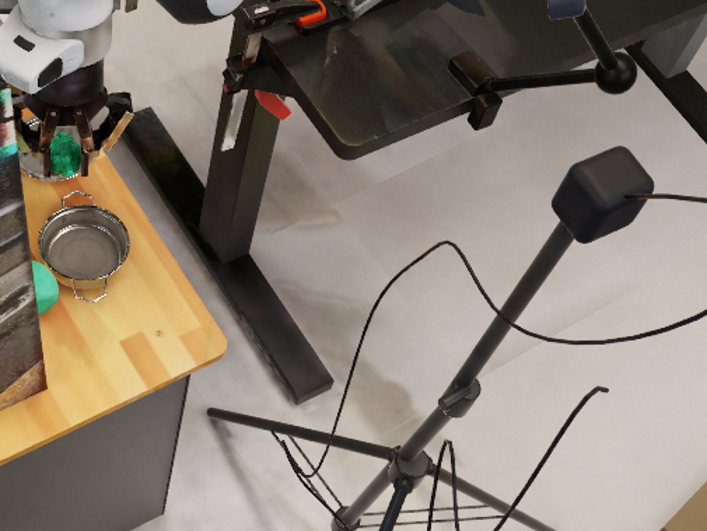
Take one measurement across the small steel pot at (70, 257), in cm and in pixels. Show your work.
True span ≈ 9.9 cm
Opposite edges: (47, 218), (117, 273)
Apparent span = √((117 − 47)² + (273 − 218)²) = 89 px
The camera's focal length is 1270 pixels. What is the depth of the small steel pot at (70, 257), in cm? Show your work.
Depth = focal length × true span ÷ apparent span = 1270 × 9.9 ÷ 89 = 141.3 cm
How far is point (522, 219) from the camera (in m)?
2.268
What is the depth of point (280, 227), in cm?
218.4
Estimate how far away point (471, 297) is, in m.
2.170
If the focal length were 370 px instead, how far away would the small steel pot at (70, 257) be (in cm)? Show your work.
Depth = focal length × true span ÷ apparent span = 370 × 9.9 ÷ 89 = 41.2 cm
